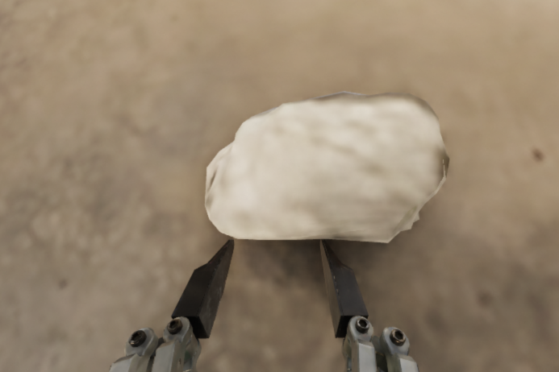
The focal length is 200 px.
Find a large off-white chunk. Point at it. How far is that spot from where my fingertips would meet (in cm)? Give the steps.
Where the fingertips would meet: pixel (277, 239), depth ~ 14.5 cm
Large off-white chunk: pixel (375, 196), depth ~ 10.5 cm
Forward = object depth - fingertip depth = 10.5 - 14.5 = -4.0 cm
Right of the fingertips ~ 5.5 cm
Down from the fingertips ~ -3.0 cm
Straight-line distance = sqrt(forward**2 + right**2 + down**2) = sqrt((-4.0)**2 + 5.5**2 + (-3.0)**2) = 7.4 cm
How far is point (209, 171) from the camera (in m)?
0.15
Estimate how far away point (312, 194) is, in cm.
10.5
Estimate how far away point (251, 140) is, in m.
0.13
